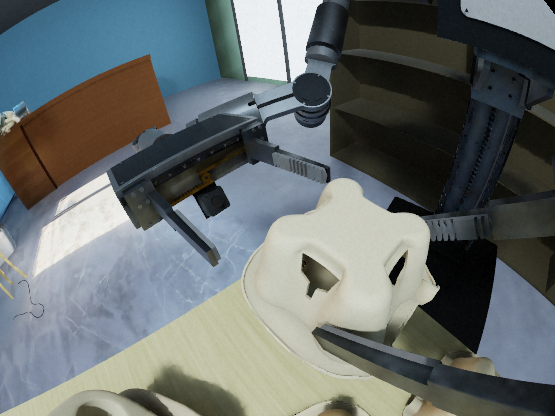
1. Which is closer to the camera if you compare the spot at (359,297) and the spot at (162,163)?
spot at (359,297)
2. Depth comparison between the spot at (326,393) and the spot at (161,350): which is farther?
spot at (161,350)
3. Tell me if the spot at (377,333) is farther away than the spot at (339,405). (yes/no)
no
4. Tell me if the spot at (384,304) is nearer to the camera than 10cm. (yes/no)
yes
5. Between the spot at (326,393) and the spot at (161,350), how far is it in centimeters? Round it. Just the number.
17
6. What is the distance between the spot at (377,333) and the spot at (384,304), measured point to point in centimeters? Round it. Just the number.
2
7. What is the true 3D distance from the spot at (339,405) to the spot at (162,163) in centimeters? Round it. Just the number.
26
